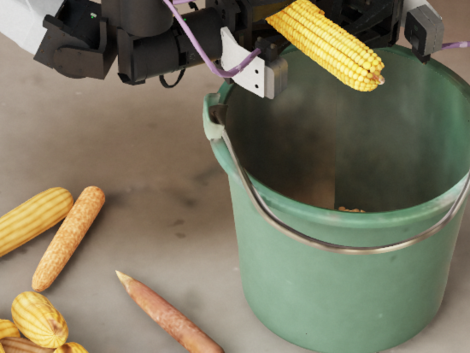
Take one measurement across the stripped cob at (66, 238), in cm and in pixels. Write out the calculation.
Actual span: about 2.9 cm
Endpoints: (56, 232), (77, 245)
Apparent span = sqrt((77 - 56)^2 + (245 - 232)^2) = 25 px
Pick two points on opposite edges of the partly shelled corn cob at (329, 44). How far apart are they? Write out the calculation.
Actual span: about 4.5 cm
Endpoints: (316, 61), (342, 28)
Apparent span = sqrt((342 - 316)^2 + (61 - 28)^2) = 42 px
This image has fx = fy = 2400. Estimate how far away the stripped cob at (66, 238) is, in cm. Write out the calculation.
Distance = focal length * actual span / apparent span = 2400 * 2.9 / 25 = 278.4 cm
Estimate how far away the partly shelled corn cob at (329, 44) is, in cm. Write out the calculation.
Distance = focal length * actual span / apparent span = 2400 * 4.5 / 42 = 257.1 cm
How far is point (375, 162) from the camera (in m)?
2.85
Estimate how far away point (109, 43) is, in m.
2.54
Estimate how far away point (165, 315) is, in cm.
272.3
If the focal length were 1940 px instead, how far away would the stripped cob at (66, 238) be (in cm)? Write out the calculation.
Distance = focal length * actual span / apparent span = 1940 * 2.9 / 25 = 225.0 cm
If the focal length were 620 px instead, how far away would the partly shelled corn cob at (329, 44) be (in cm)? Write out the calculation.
Distance = focal length * actual span / apparent span = 620 * 4.5 / 42 = 66.4 cm
